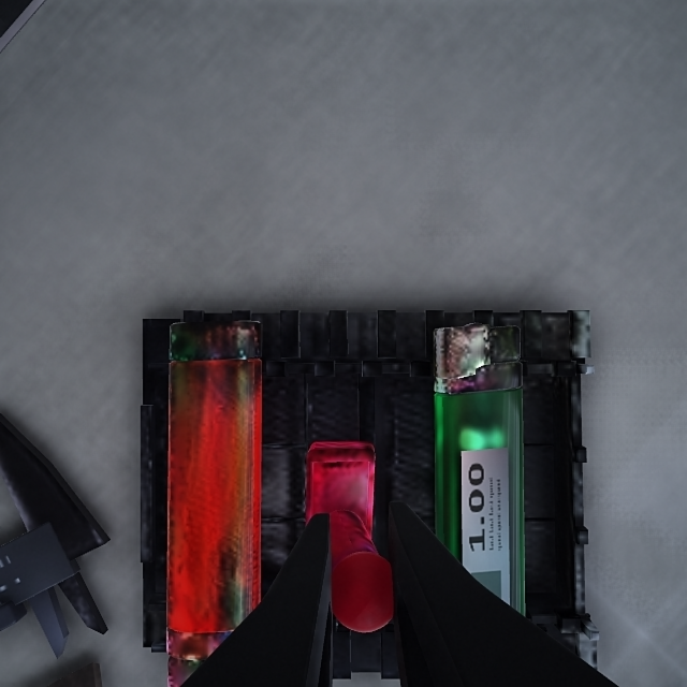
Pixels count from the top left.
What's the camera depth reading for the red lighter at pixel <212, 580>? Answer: 12.8 cm
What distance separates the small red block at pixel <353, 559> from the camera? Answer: 10.5 cm
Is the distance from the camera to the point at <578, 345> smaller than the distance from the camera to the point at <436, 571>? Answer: no
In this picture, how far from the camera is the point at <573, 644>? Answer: 14.4 cm
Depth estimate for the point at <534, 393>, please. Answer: 15.6 cm
